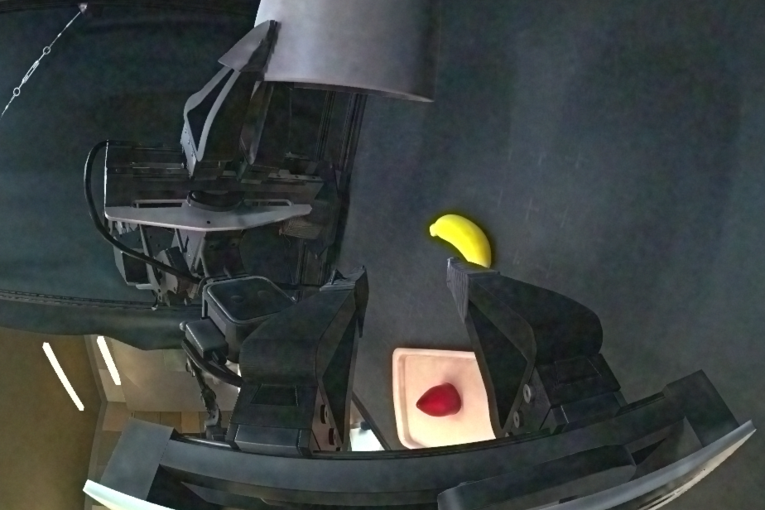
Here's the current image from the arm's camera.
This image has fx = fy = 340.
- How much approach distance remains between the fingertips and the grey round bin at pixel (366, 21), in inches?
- To be level with the grey round bin, the gripper must still advance 2.0 inches.
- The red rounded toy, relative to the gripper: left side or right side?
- The red rounded toy is positioned to the gripper's right.
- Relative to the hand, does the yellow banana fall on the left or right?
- The yellow banana is positioned to the gripper's right.
